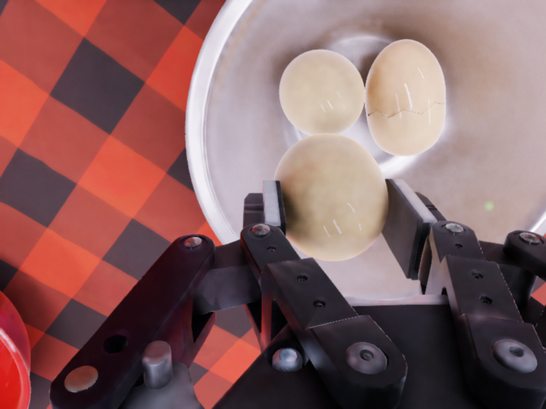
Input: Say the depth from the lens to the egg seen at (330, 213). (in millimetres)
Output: 145 millimetres.
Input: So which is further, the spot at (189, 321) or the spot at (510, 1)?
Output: The spot at (510, 1).
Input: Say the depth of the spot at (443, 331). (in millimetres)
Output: 93 millimetres.
